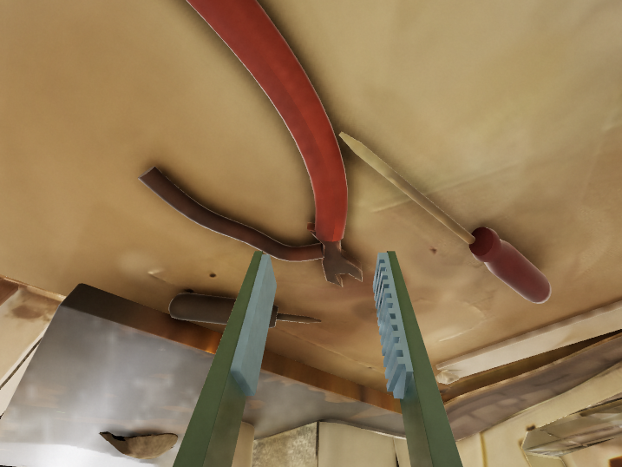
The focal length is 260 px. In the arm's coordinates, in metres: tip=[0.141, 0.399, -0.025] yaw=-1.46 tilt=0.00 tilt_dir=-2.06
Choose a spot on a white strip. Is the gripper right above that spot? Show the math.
White strip: pixel (598, 322)
Where the gripper would land: (326, 209)
Offset right in the image ≈ 0.257 m
Offset up in the image ≈ -0.142 m
Image right, in the arm's axes = (cos(yaw), sin(yaw)) = (cos(-1.46), sin(-1.46)) = (0.111, -0.994)
Image up, in the arm's axes = (-sin(yaw), cos(yaw)) = (0.994, 0.111)
Move = offset right * image right + offset up * image up = 0.257 * (0.111, -0.994) + (-0.142) * (0.994, 0.111) = (-0.113, -0.271) m
Goal = tip + move = (0.141, 0.399) + (-0.113, -0.271) = (0.028, 0.128) m
Distance to move = sqrt((-0.113)^2 + (-0.271)^2) = 0.294 m
Lined up (within 0.02 m)? 0.294 >= 0.02, so no
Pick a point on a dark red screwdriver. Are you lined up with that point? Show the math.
Dark red screwdriver: pixel (509, 262)
Where the gripper would land: (326, 209)
Offset right in the image ≈ 0.118 m
Offset up in the image ≈ -0.036 m
Image right, in the arm's axes = (cos(yaw), sin(yaw)) = (cos(-1.46), sin(-1.46)) = (0.111, -0.994)
Image up, in the arm's axes = (-sin(yaw), cos(yaw)) = (0.994, 0.111)
Move = offset right * image right + offset up * image up = 0.118 * (0.111, -0.994) + (-0.036) * (0.994, 0.111) = (-0.023, -0.121) m
Goal = tip + move = (0.141, 0.399) + (-0.023, -0.121) = (0.118, 0.278) m
Distance to move = sqrt((-0.023)^2 + (-0.121)^2) = 0.123 m
Lined up (within 0.02 m)? 0.123 >= 0.02, so no
